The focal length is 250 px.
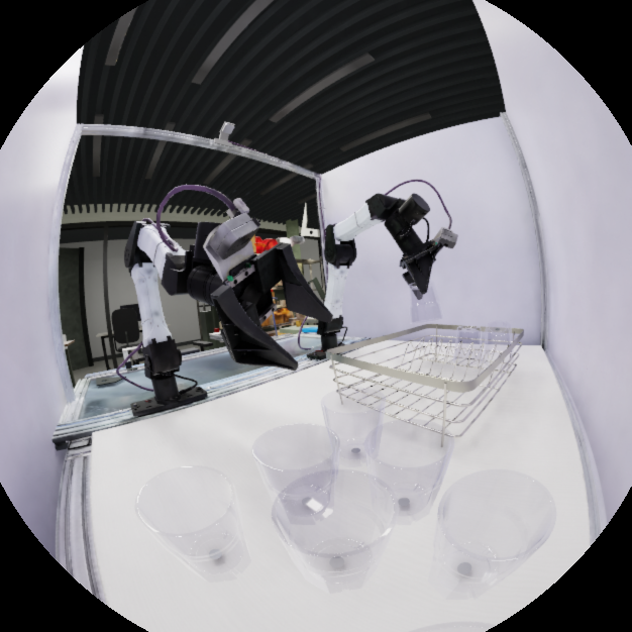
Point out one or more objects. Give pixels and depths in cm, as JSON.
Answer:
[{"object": "clear cup", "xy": [418, 312], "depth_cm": 50.9}, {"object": "wire dish rack", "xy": [448, 386], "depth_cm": 25.9}]

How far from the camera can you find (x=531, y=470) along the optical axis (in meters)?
0.17

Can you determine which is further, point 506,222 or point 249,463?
point 506,222

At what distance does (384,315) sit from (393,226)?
2.013ft

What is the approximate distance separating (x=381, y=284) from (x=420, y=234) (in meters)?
0.29

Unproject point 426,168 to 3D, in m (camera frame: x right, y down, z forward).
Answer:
(0.475, -0.636, 0.854)

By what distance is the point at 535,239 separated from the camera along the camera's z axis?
0.61 m

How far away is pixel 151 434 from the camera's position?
357mm

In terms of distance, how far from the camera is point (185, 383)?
27.39 inches

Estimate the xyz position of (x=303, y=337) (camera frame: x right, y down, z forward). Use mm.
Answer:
(-73, 125, 1417)

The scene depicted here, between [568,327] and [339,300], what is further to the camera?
[339,300]

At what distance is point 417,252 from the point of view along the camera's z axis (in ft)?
1.62

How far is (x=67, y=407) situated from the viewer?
401mm

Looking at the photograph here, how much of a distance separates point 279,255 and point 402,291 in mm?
836

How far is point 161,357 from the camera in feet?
1.50

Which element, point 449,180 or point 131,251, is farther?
point 449,180

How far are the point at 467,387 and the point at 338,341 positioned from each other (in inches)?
37.91

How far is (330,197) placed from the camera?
4.040ft
